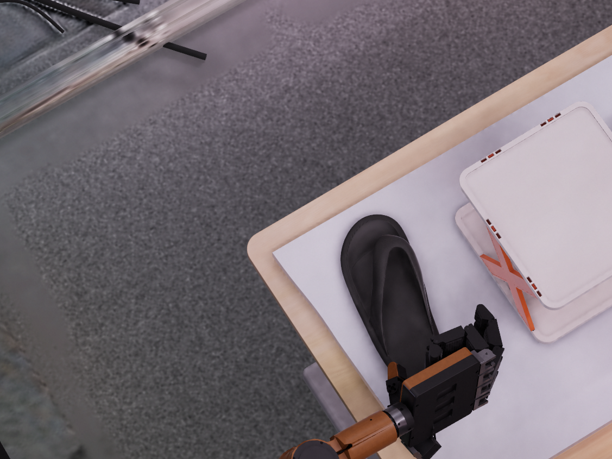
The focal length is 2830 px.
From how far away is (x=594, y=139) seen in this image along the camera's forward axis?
4.29 meters

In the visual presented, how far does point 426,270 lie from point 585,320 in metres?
0.26

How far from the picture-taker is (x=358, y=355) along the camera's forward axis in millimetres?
4352

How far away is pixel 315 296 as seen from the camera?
4.39 metres

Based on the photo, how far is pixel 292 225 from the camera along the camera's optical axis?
175.10 inches

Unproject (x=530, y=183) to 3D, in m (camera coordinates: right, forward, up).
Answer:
(0.338, 4.263, 0.069)

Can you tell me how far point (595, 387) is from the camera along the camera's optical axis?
14.206 ft

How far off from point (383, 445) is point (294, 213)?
0.55 metres

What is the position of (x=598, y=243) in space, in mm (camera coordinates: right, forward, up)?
(437, 4228, -21)

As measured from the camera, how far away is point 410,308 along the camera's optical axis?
14.277 ft

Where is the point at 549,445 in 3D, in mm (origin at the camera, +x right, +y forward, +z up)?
(370, 4299, -328)

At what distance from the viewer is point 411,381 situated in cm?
404.3

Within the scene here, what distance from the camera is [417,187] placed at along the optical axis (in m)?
4.45

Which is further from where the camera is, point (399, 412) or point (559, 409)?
point (559, 409)

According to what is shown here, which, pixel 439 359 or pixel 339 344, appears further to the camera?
pixel 339 344

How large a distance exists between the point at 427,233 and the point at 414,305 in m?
0.13

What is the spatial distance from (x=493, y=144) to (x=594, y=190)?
26.5 cm

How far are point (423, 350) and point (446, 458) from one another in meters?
0.17

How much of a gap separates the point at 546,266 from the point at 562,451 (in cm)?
29.6

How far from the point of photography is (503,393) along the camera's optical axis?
14.200ft

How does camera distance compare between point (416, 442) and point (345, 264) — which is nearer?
point (416, 442)
